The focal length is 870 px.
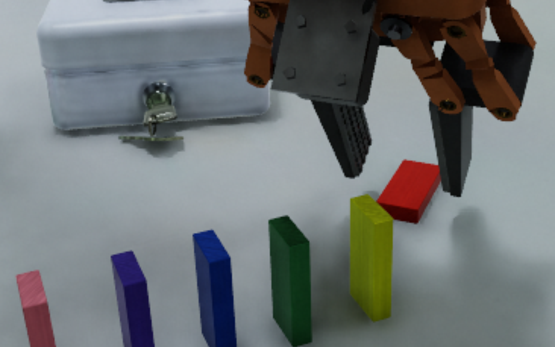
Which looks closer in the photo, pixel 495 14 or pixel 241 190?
pixel 495 14

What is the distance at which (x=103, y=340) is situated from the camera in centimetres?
31.4

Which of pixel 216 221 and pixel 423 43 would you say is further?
pixel 216 221

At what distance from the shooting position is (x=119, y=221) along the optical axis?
385 millimetres

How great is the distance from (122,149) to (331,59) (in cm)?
21.6

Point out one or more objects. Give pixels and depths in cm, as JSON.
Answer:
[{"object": "silver cash box key", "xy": [156, 115], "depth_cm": 44.1}, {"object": "pink domino", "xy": [41, 344], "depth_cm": 27.0}, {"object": "blue domino", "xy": [216, 268], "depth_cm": 28.1}, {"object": "green domino", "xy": [287, 237], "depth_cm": 29.0}, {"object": "yellow domino", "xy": [369, 235], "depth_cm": 30.3}]

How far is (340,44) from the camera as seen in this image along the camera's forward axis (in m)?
0.255

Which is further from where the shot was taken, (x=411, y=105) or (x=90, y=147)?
(x=411, y=105)

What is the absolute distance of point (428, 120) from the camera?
0.464 m

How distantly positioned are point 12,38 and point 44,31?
183 millimetres

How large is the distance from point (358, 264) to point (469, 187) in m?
0.106

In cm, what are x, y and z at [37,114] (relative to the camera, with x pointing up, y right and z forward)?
(3.4, -13.7, 49.0)

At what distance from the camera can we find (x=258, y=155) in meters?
0.436

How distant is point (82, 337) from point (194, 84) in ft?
0.593

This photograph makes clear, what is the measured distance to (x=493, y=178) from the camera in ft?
1.337

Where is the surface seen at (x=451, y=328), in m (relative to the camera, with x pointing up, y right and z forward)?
(-0.055, 0.062, 0.314)

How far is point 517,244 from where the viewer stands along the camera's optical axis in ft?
1.176

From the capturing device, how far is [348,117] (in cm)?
34.9
